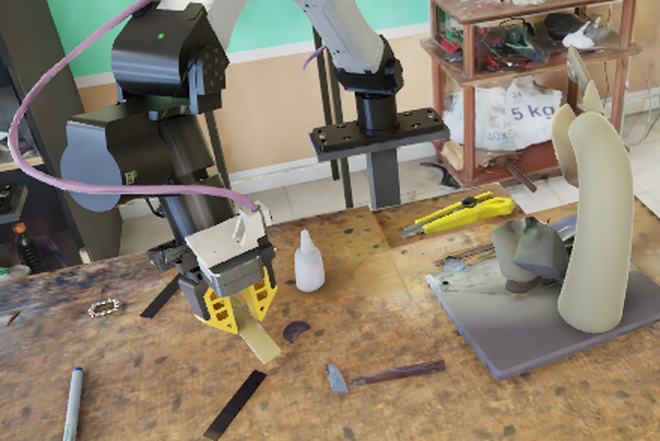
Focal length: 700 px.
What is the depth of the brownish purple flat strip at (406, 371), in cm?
65.7
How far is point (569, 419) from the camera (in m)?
0.60
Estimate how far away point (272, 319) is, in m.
0.73
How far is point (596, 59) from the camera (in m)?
2.28
